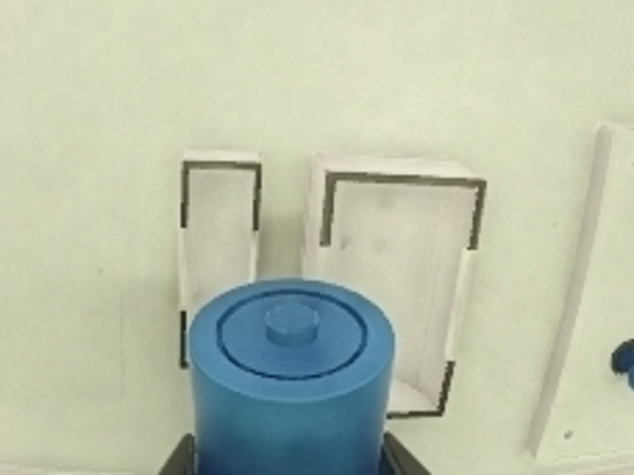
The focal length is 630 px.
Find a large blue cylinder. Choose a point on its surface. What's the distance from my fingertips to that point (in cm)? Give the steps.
Where the fingertips would meet: pixel (291, 463), depth ≈ 10.8 cm
Large blue cylinder: pixel (262, 401), depth ≈ 8.3 cm
Ahead = object depth - fingertip depth = 8.3 - 10.8 = -2.5 cm
Right of the fingertips ≈ -0.6 cm
Down from the fingertips ≈ -1.9 cm
Distance = √(ahead² + right² + down²) = √((-2.5)² + (-0.6)² + (-1.9)²) = 3.2 cm
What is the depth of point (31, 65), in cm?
14.6
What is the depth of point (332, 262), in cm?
15.8
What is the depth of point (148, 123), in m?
0.152
